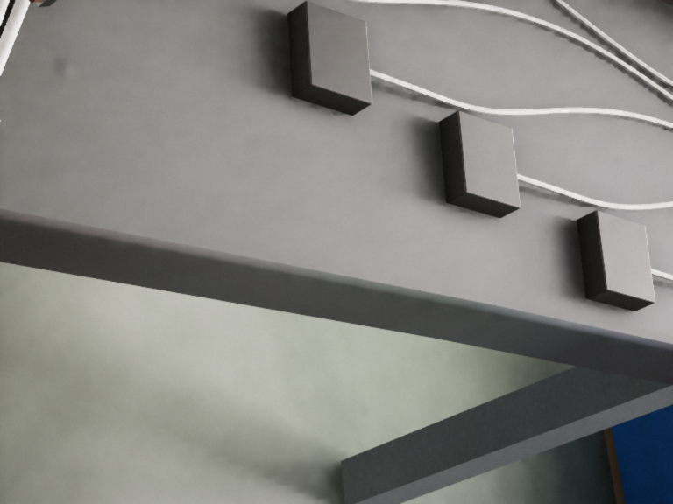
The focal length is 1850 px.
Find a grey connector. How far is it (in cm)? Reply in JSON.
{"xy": [464, 156], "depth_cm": 58.9}
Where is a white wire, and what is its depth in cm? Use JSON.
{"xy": [597, 30], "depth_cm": 67.2}
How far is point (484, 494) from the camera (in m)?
1.662
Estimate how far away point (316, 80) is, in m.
0.557
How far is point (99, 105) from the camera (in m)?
0.513
